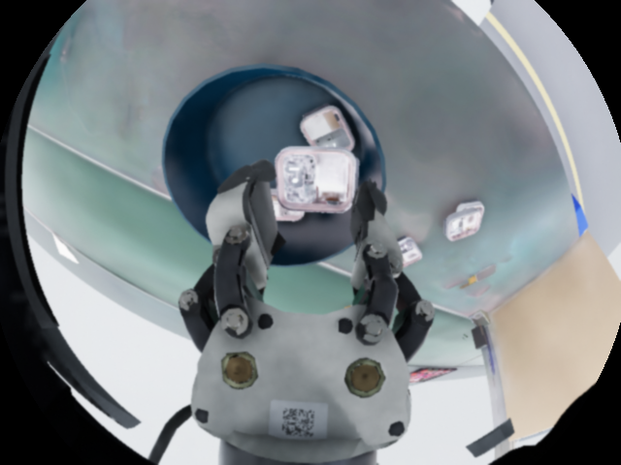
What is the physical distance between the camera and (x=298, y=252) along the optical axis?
0.732 ft

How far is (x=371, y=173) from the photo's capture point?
6.74 inches

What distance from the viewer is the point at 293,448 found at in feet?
0.133

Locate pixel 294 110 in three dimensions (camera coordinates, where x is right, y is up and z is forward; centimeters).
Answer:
(-1.4, 10.8, 17.7)

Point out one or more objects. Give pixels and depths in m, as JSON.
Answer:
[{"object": "pink case", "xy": [332, 178], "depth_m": 0.122}]

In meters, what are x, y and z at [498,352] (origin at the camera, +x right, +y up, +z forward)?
(0.438, -0.279, 0.333)

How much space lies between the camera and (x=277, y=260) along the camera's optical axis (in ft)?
0.723

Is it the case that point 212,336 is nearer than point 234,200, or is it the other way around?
point 212,336

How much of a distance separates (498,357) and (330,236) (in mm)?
517

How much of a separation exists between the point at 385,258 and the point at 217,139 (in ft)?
0.653

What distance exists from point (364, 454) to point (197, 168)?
0.783 ft

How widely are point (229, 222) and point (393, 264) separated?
70mm

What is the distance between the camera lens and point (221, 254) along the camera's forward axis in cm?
7.4

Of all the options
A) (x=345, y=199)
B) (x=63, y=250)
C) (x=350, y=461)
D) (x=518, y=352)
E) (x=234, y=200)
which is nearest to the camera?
(x=350, y=461)

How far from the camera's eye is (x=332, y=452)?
0.039 metres

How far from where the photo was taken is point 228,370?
0.188ft

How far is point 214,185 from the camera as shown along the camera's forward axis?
8.83 inches

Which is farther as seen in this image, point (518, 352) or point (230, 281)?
point (518, 352)
